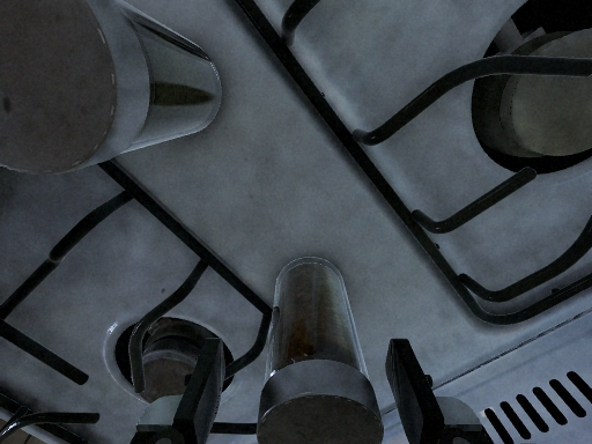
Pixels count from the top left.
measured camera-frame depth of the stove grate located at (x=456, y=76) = 112 mm
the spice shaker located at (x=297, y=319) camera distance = 125 mm
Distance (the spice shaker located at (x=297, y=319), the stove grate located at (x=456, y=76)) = 119 mm
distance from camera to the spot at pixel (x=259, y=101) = 142 mm
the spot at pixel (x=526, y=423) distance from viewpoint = 176 mm
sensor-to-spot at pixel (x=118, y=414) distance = 271 mm
